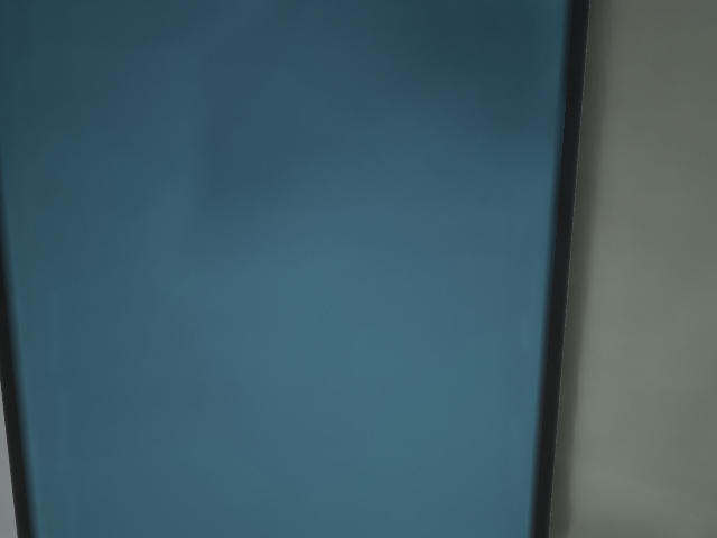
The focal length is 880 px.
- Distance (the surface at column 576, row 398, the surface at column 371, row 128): 2 inches
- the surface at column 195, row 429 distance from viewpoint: 4 inches
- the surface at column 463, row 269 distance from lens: 4 inches
